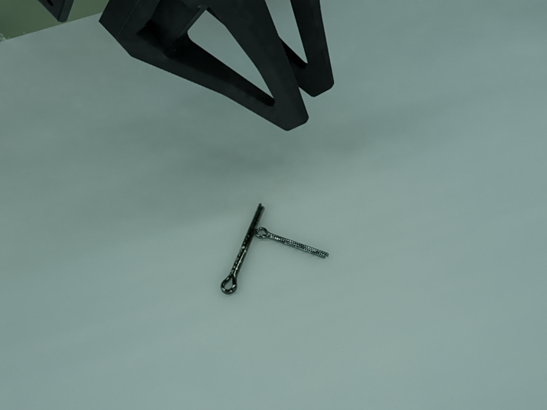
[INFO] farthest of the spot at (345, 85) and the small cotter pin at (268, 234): the spot at (345, 85)
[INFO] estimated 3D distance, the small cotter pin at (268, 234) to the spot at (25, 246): 14.5 centimetres
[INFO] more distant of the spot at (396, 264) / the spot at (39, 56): the spot at (39, 56)
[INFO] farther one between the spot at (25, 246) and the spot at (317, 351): the spot at (25, 246)
